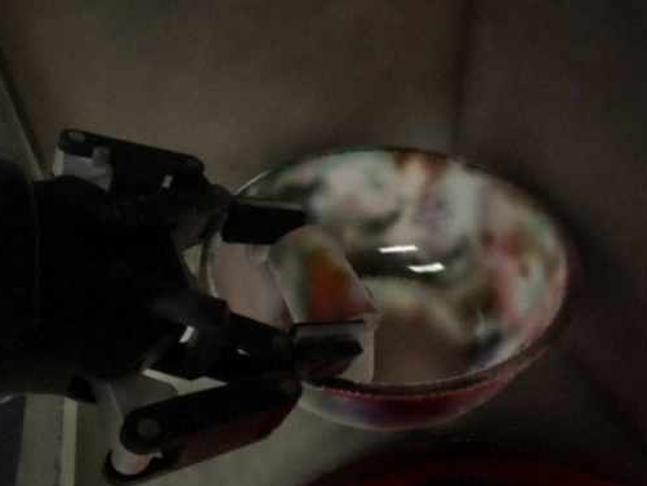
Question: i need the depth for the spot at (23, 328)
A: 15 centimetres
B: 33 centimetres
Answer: A

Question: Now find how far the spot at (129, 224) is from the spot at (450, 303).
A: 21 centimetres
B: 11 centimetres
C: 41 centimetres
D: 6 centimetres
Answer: A

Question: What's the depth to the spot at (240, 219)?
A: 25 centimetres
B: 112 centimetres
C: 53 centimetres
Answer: A

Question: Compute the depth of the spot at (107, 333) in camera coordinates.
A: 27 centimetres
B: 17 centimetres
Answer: B

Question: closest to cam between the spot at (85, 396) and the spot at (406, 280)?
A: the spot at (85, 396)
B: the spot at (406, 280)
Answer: A

